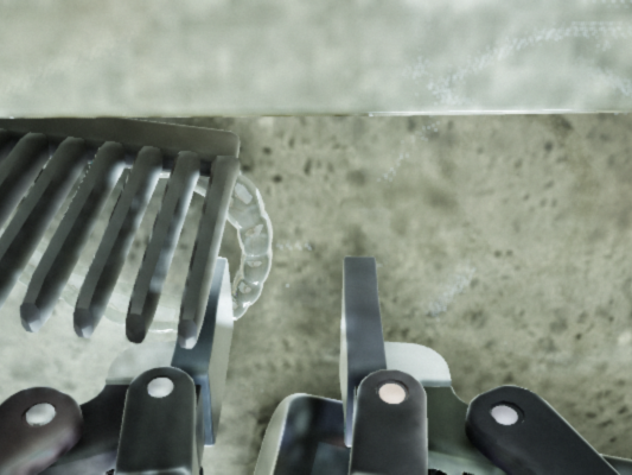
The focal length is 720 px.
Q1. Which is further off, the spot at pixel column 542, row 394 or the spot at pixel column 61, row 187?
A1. spot at pixel column 542, row 394

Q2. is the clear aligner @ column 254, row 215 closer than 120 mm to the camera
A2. no

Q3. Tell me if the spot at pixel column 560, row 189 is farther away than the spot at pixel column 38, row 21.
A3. yes

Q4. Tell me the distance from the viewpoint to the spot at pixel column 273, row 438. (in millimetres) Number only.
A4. 178

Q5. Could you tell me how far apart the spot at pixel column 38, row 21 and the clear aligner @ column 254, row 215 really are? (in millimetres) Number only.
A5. 86

